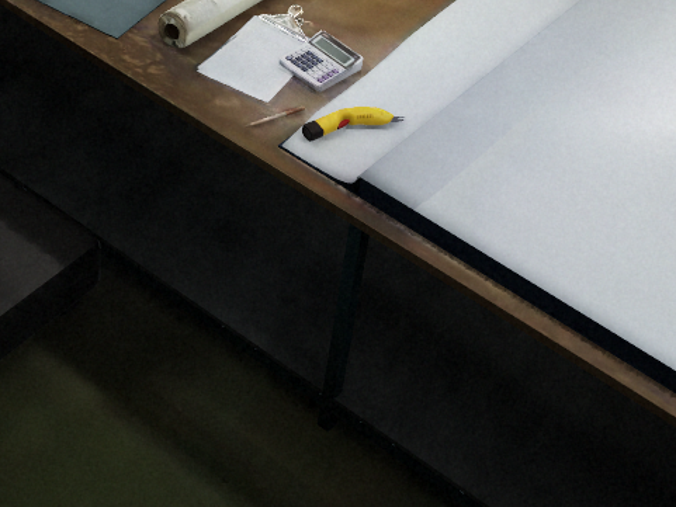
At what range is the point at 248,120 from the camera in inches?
137.01

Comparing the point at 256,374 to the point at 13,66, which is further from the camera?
the point at 13,66

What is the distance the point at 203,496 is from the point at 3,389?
59.6cm

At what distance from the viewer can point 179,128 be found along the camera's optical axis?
4.46 m

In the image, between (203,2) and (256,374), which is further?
(256,374)

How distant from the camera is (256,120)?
3.48 metres

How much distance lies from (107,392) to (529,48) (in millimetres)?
1371

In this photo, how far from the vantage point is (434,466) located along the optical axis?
368.9 centimetres

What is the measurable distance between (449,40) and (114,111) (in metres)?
1.18

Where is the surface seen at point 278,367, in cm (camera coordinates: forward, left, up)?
(388.7, 15.0, -28.9)

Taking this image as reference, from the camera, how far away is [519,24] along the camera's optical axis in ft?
12.62

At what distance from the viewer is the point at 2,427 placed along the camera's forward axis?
12.431ft

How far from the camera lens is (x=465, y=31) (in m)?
3.80

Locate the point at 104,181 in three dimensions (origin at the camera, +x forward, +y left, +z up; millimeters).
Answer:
(4265, 653, 200)

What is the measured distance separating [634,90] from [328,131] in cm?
76.2

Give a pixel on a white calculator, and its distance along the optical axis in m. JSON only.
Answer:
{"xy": [330, 61], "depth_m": 3.625}

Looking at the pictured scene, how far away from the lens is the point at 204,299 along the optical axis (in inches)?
157.11
